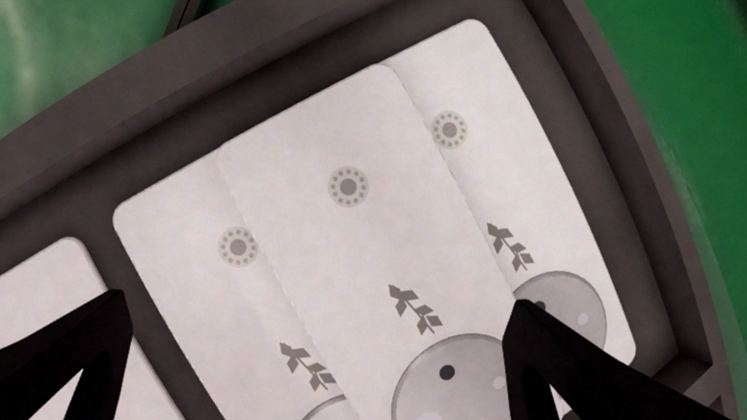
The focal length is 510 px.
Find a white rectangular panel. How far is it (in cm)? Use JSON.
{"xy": [411, 361], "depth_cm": 17.2}
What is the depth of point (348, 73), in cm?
18.2
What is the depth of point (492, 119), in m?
0.180
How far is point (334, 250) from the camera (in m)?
0.172
